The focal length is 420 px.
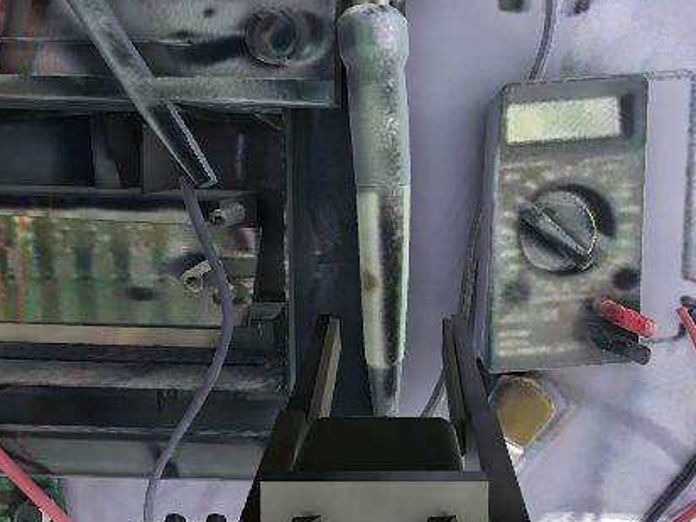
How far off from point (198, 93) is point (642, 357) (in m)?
0.201

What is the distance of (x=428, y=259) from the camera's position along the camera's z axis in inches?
8.64

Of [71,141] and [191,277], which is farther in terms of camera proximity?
[71,141]

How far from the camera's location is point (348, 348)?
18.8cm

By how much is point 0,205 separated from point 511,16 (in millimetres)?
240

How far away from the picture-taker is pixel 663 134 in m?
0.190

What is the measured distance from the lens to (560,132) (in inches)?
6.62

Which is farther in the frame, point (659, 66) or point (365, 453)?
point (659, 66)

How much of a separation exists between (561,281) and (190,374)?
172mm

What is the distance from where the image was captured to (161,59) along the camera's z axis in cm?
15.0

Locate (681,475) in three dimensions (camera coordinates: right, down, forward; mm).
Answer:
(188, 118, 222)

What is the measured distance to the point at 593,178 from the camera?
17.0 centimetres

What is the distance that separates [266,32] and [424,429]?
0.138m

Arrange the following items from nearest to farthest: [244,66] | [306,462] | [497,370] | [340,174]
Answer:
[306,462] < [244,66] < [340,174] < [497,370]

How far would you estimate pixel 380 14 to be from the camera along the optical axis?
5.02 inches

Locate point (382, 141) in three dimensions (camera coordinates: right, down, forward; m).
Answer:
(0.014, -0.043, 0.142)

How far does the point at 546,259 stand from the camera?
177 millimetres
